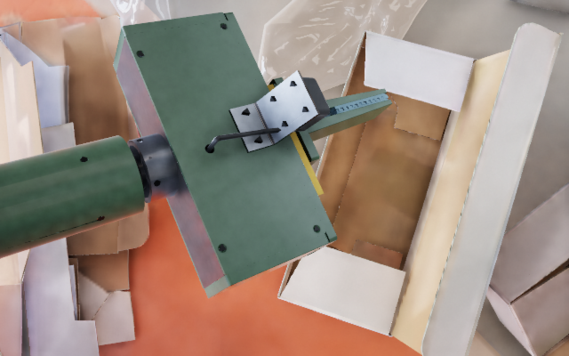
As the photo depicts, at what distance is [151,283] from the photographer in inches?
18.45

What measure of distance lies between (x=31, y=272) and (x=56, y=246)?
31mm

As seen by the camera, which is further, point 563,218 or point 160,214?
point 160,214

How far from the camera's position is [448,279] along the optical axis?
0.300 metres

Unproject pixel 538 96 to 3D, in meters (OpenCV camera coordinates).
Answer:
(0.152, -0.049, 0.317)

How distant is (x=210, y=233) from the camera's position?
0.270 meters

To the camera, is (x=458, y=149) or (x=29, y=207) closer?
(x=29, y=207)

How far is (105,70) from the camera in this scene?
48.2 cm

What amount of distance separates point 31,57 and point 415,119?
0.349 m

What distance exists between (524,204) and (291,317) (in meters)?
0.212

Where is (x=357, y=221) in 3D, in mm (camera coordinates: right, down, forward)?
(60, 36, 436)

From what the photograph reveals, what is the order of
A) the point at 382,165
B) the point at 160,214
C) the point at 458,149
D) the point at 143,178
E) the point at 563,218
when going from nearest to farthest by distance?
the point at 143,178 → the point at 563,218 → the point at 458,149 → the point at 382,165 → the point at 160,214

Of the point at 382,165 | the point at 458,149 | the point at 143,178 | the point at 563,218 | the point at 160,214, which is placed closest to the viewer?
the point at 143,178

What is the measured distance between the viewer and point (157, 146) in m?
0.280

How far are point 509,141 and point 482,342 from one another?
0.187m

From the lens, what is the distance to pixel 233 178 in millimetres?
286

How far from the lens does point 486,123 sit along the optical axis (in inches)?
14.32

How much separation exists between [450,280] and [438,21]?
25.3cm

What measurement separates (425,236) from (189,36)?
0.715ft

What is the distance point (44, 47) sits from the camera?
49.6cm

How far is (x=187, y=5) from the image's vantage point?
49.9cm

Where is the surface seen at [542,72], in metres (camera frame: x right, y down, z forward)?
(0.155, -0.063, 0.318)
